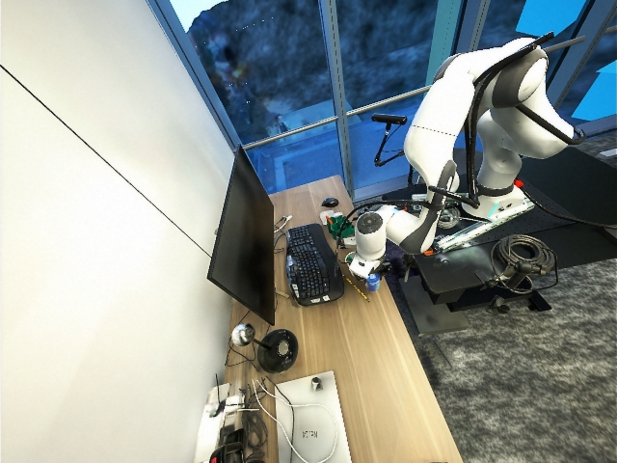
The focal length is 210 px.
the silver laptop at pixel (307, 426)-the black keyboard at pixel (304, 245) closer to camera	the silver laptop
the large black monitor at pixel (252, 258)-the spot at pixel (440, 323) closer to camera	the large black monitor at pixel (252, 258)
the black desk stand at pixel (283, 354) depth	0.756 metres
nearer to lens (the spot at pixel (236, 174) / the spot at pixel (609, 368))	the spot at pixel (236, 174)
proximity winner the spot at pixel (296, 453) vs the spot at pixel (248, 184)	the spot at pixel (296, 453)
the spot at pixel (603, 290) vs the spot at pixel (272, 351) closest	the spot at pixel (272, 351)
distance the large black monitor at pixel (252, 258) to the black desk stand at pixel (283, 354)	0.365 metres
